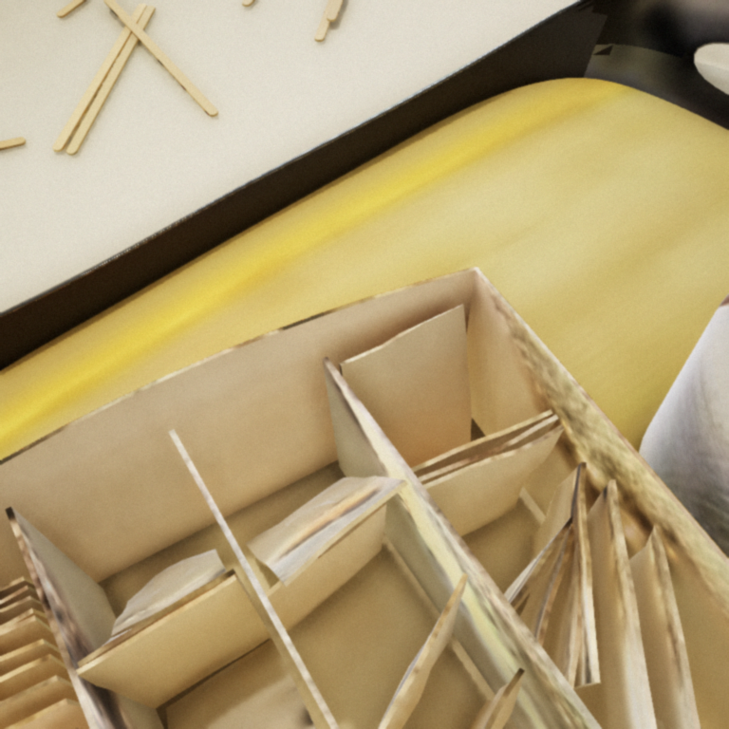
Q: Which is closer to the camera if you compare the beige stirrer near column 209, row 111 and the tea sachet near column 271, row 549?
A: the tea sachet
Q: Say the depth of the spot at pixel column 42, row 551. Round it.
A: 18 cm
Q: Given the spot at pixel column 277, row 323 and the spot at pixel column 214, row 457, return the one farther from the camera.
A: the spot at pixel column 277, row 323
Q: Say the depth of the spot at pixel column 486, row 245. Round it.
A: 30 cm
Q: At what distance from the camera does the spot at pixel column 696, row 194 appear? Round it.
A: 31 cm
Q: Where along the depth axis is the spot at pixel column 508, row 181, counting from the camera? Round it.
A: 32 cm
Q: Find the distance between the spot at pixel column 456, row 176 and the camera. Round it.
A: 32 cm
